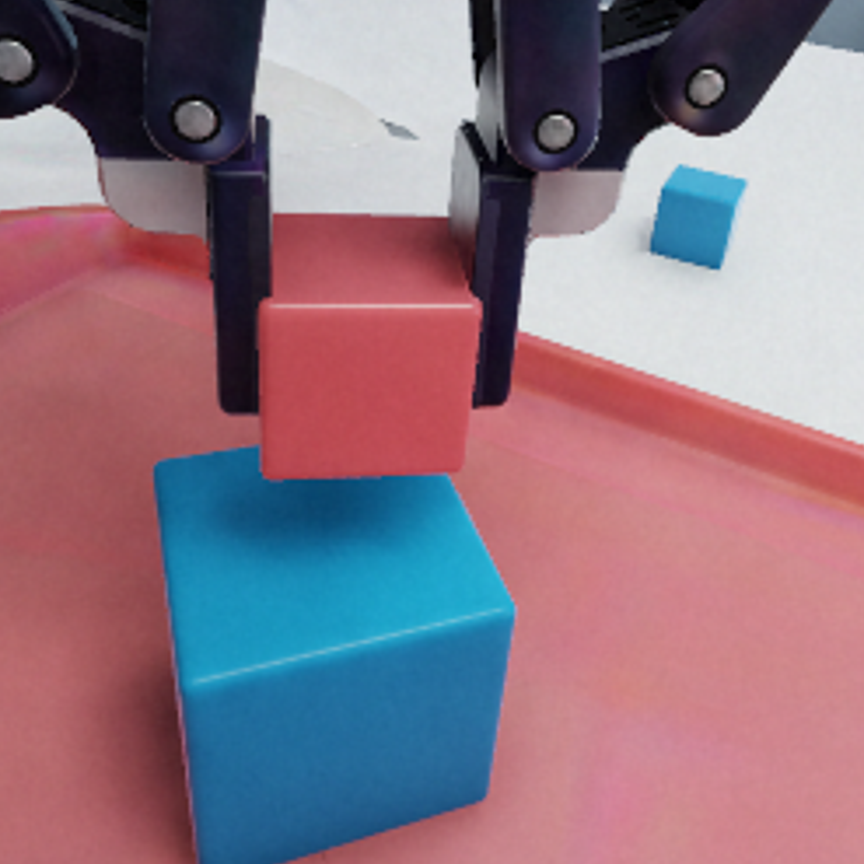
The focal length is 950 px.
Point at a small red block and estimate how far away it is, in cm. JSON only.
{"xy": [327, 393], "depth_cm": 12.8}
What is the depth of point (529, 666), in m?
0.196
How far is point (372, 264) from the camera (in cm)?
13.2
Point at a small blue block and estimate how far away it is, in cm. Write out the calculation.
Pixel: (715, 211)
Endpoints: (685, 261), (708, 171)
Size in the image = √((708 - 685)² + (261 - 171)²) = 93 px
True size ≈ 3.6 cm
Depth = focal length × true size / size in the image = 950 × 3.6 / 93 = 36.8 cm
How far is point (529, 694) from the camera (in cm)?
19.0
